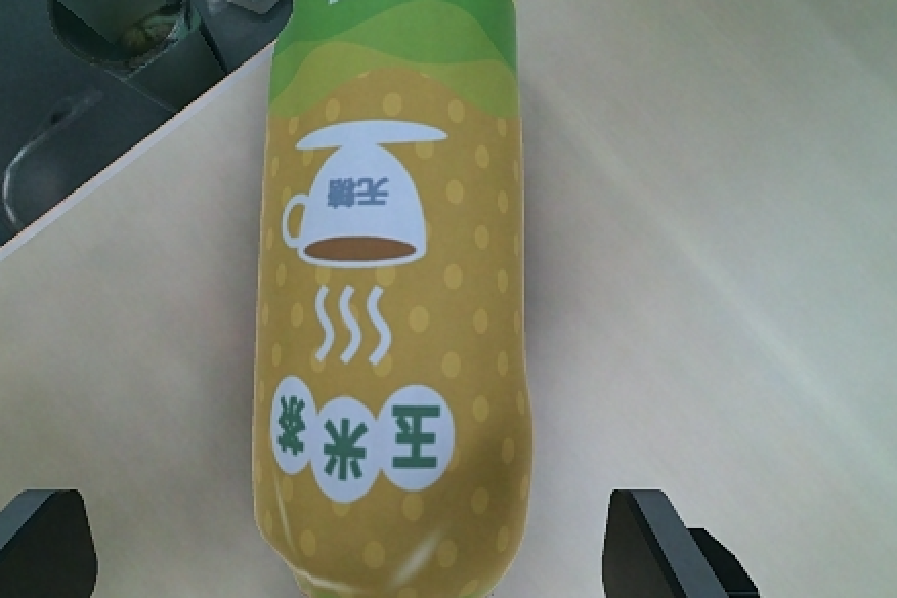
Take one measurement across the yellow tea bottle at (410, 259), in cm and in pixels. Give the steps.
Real size ≈ 6.4 cm
Edge pixels: (258, 259), (523, 259)
Size in pixels = 523 - 258 = 265 px
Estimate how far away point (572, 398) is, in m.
0.165
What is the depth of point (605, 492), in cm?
16.2
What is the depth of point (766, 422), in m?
0.165
